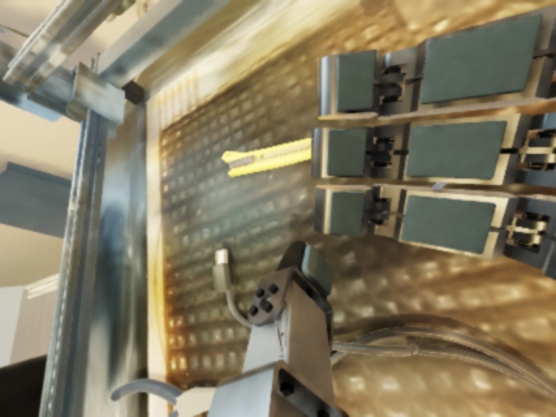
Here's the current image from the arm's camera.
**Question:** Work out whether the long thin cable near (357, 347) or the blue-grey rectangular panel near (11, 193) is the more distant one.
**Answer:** the blue-grey rectangular panel

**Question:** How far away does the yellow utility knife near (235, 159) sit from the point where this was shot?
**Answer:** about 21cm

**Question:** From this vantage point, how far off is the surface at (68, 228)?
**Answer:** about 21cm

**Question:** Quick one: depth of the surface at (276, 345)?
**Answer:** about 7cm

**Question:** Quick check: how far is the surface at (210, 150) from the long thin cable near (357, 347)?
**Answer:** about 22cm

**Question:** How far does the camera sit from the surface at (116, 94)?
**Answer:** about 28cm

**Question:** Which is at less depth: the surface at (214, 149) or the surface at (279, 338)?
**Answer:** the surface at (279, 338)

